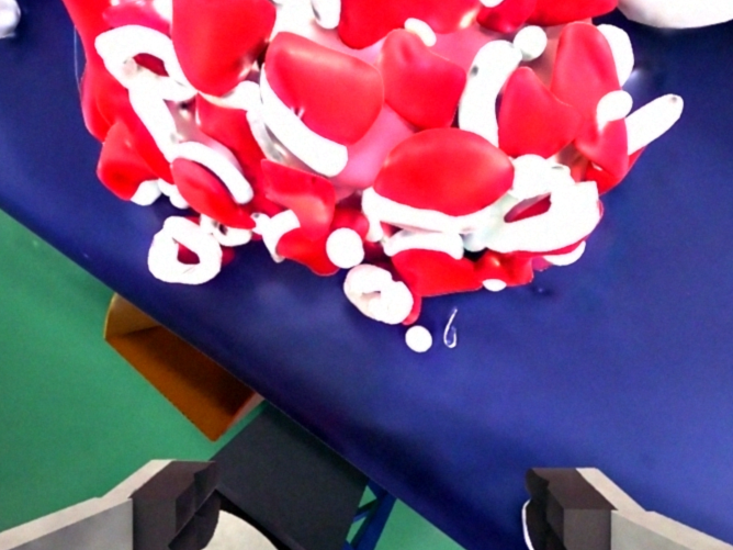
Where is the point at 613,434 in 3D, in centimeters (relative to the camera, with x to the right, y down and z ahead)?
(14.7, 9.5, 20.1)

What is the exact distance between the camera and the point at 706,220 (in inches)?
6.87

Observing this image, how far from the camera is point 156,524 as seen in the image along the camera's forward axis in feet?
0.214

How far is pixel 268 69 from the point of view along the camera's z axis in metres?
0.148

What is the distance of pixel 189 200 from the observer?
0.694ft

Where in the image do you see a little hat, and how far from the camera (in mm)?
[201, 22], 169 mm

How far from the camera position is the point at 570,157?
0.168 meters

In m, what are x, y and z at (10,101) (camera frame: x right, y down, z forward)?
(-0.289, -0.141, 0.292)

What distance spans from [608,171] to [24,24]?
414mm

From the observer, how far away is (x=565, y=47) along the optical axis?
150mm

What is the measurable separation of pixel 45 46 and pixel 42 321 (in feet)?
4.927

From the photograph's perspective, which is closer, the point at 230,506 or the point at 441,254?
the point at 441,254

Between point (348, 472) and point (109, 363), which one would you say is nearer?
point (348, 472)

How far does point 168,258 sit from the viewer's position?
24.2 cm

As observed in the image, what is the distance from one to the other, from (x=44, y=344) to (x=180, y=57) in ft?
5.555

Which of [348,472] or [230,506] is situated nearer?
[230,506]

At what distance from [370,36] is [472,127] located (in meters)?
0.071

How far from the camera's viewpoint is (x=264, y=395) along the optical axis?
10.46 inches
